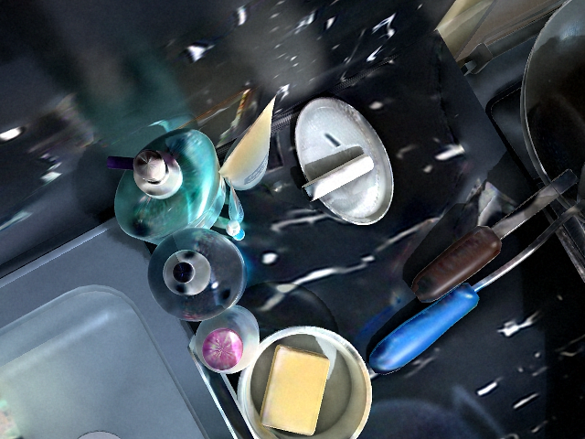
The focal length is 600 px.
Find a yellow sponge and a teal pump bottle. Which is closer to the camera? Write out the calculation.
Yellow sponge: pixel (293, 391), depth ≈ 56.1 cm
Teal pump bottle: pixel (164, 176), depth ≈ 39.5 cm
Compare the depths: 39.5 < 56.1
Closer to the camera: teal pump bottle
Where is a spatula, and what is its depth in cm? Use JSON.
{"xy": [411, 343], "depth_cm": 59.2}
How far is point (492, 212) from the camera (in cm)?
62.5
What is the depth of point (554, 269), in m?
0.62
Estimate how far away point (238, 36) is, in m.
0.38
